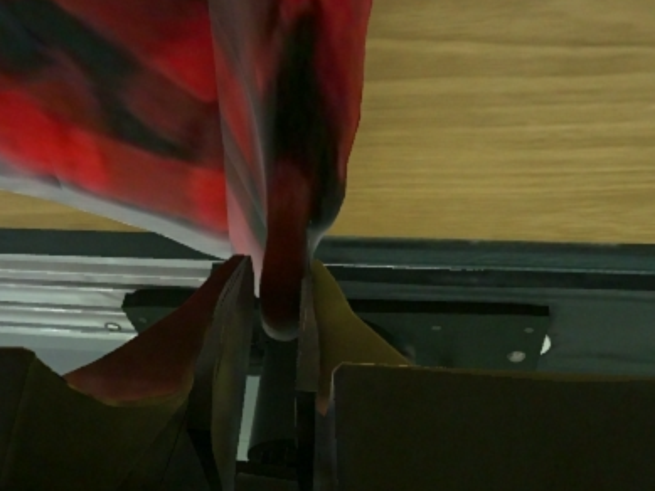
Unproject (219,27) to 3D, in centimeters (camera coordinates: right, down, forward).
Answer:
(-2.6, -5.3, 16.1)

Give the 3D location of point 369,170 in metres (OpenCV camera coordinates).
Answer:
(0.015, -0.027, 0.245)

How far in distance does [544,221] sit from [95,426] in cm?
23.7

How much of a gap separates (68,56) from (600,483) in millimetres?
204

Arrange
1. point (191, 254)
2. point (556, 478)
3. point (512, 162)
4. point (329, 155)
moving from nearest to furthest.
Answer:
point (556, 478) → point (329, 155) → point (512, 162) → point (191, 254)

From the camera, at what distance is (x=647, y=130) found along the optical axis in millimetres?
214

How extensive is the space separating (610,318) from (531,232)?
0.222ft

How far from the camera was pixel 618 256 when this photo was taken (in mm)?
269

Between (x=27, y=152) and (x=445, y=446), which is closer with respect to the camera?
(x=445, y=446)

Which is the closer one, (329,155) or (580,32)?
(329,155)

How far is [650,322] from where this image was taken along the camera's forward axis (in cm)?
29.6

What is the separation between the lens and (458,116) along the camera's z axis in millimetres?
218

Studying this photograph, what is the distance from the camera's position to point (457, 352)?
12.79 inches

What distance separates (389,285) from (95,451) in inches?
10.17

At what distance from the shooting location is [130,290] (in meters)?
0.336

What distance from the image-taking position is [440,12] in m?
0.187

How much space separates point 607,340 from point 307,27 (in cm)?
25.4

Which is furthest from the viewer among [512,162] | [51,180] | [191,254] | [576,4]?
[191,254]

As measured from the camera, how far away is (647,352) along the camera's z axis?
0.318m

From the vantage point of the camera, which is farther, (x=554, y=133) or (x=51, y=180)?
(x=51, y=180)

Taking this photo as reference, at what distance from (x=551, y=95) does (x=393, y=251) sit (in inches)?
3.96

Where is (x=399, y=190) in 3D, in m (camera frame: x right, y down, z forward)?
(0.027, -0.021, 0.252)

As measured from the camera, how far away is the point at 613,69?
197 mm
